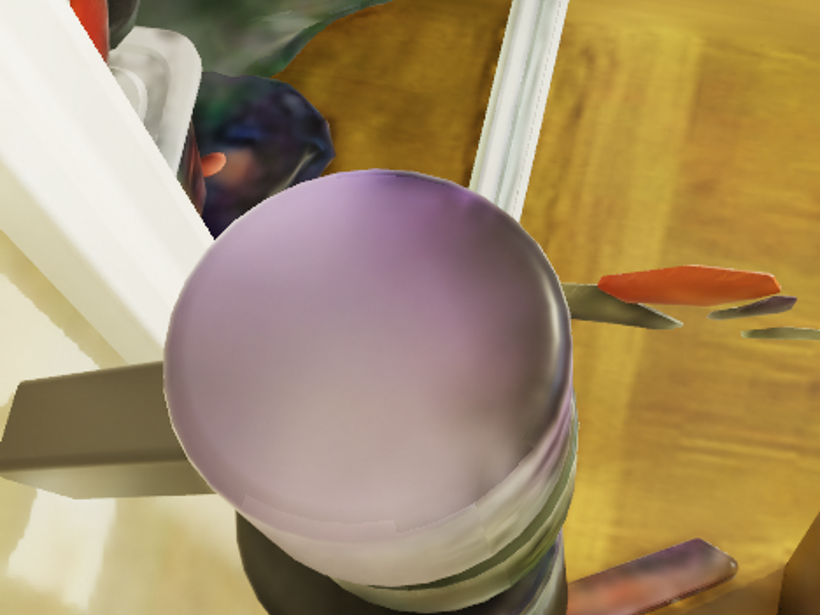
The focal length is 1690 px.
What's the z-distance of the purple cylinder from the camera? Estimated at 0.342 metres.
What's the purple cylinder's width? Probably around 0.083 metres.
